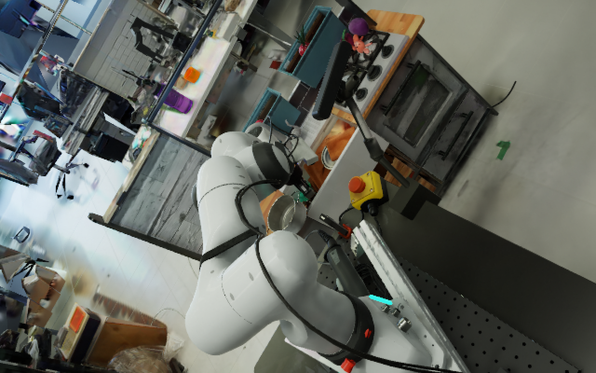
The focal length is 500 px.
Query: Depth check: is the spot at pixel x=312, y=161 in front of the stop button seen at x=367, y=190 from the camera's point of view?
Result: No
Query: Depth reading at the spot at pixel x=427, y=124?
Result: 1.78 m
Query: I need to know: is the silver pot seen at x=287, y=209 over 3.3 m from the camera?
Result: No
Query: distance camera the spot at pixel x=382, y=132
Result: 1.68 m
